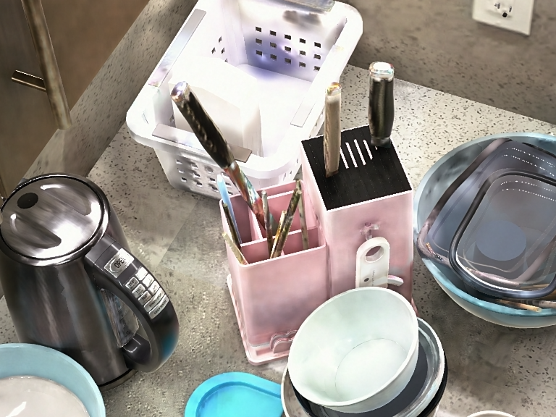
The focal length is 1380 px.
The white peeler at 370,268 is at a depth of 1.51 metres.
From the lens, the clear container lid at 520,240 is about 1.55 metres away.
In this image, the depth of the pale bowl at 366,340 is roughly 1.53 metres.
